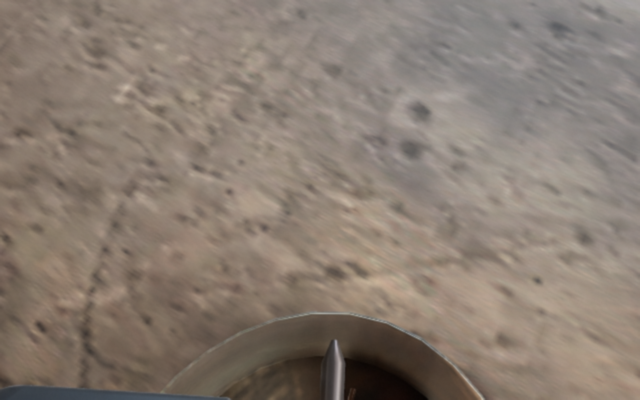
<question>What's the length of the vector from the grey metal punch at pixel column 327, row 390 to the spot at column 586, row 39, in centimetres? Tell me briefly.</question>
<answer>It comes to 21.2 cm.</answer>
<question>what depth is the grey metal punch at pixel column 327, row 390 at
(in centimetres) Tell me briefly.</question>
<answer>Somewhere near 15.4 cm.</answer>
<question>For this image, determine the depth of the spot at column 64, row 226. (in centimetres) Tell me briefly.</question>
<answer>25.1 cm.</answer>
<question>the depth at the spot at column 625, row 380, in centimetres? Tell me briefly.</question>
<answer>Its depth is about 22.1 cm.</answer>
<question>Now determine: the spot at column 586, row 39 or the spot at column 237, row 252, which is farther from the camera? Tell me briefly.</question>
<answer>The spot at column 586, row 39 is the more distant one.</answer>
